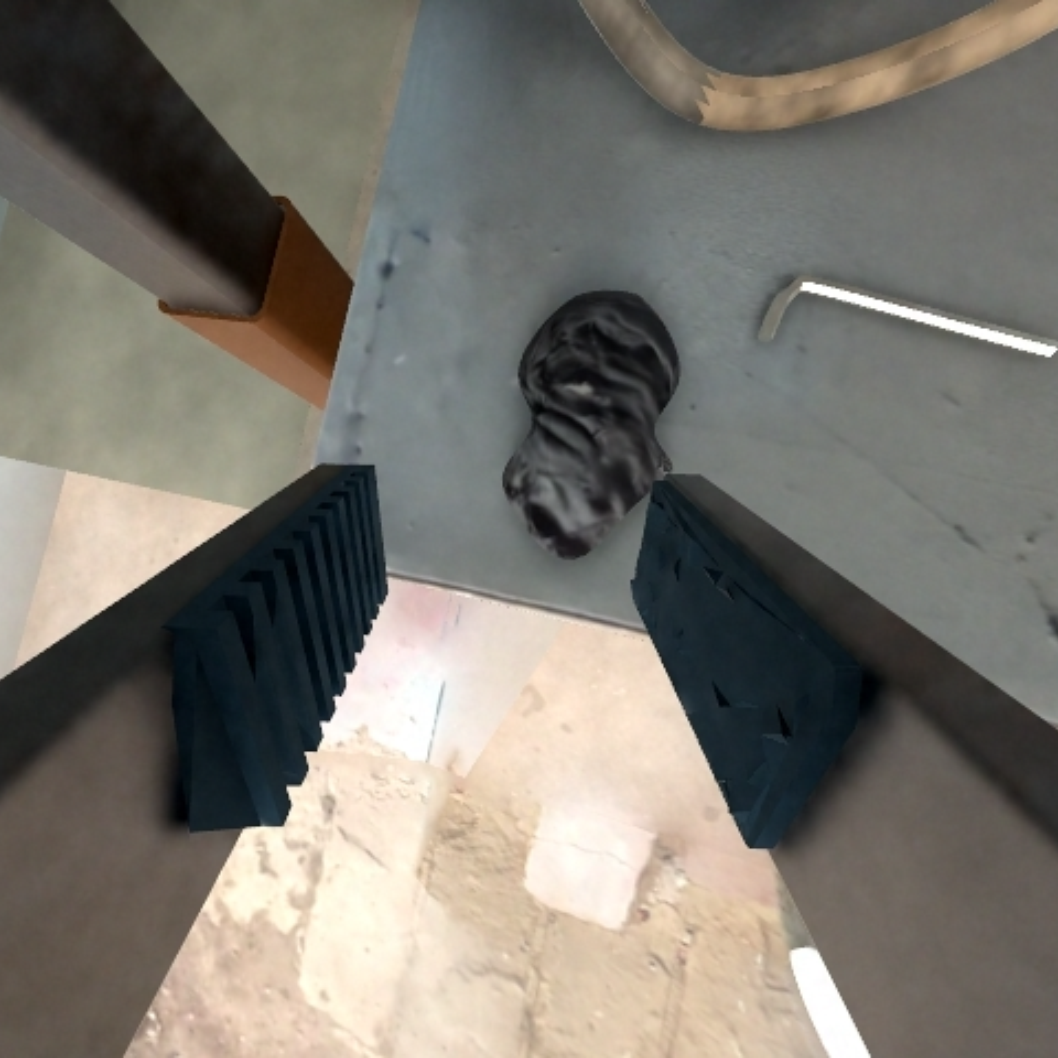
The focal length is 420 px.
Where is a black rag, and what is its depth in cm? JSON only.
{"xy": [609, 353], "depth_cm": 19.9}
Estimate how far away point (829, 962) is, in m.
0.032
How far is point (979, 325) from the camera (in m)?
0.192
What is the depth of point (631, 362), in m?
0.200
